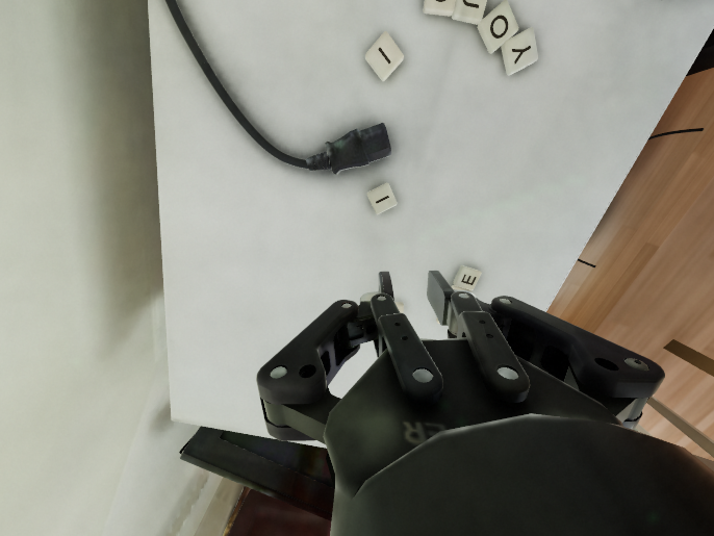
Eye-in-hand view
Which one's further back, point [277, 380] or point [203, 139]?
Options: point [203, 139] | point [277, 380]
point [203, 139]
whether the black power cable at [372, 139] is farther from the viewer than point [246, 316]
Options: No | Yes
No
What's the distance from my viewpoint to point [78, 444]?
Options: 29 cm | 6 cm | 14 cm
29 cm
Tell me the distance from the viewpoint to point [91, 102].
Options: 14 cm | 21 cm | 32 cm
21 cm
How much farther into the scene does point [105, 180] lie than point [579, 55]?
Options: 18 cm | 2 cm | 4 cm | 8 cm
8 cm
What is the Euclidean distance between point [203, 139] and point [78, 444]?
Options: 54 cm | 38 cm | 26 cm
38 cm
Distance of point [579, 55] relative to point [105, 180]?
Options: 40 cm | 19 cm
40 cm
